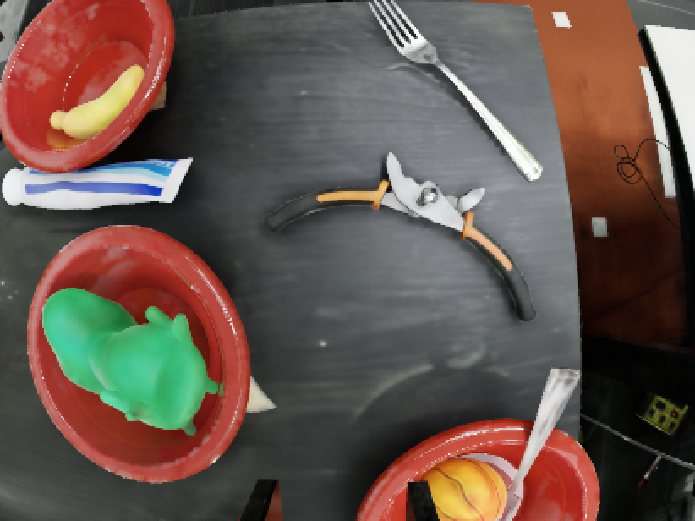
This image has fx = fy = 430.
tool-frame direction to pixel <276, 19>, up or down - up
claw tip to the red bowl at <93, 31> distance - 39.9 centimetres
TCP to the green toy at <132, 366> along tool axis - 7.5 centimetres
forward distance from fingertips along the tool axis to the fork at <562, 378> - 8.6 centimetres
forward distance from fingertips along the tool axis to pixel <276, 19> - 17.5 centimetres
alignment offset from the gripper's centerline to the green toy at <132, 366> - left by 11.6 centimetres, up by 2.4 centimetres
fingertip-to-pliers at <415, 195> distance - 20.9 centimetres
